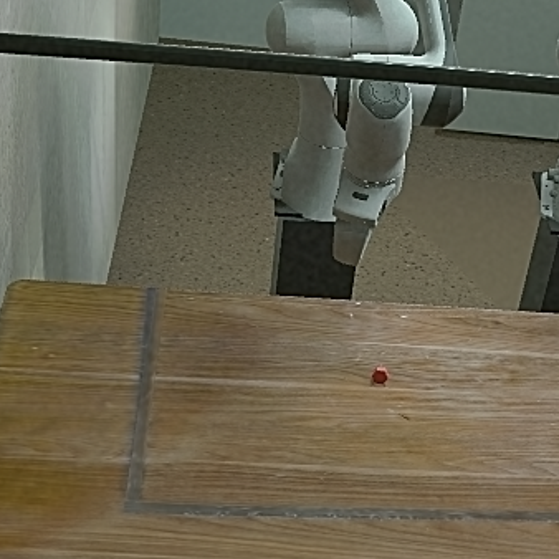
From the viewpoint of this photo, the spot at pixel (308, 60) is 1.08 meters away.
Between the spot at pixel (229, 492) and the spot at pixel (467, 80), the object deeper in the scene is the spot at pixel (229, 492).
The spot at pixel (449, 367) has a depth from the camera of 2.10 meters.
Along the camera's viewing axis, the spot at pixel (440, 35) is 1.89 meters out.
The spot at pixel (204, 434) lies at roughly 1.93 meters from the camera.
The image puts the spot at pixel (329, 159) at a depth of 2.34 meters.
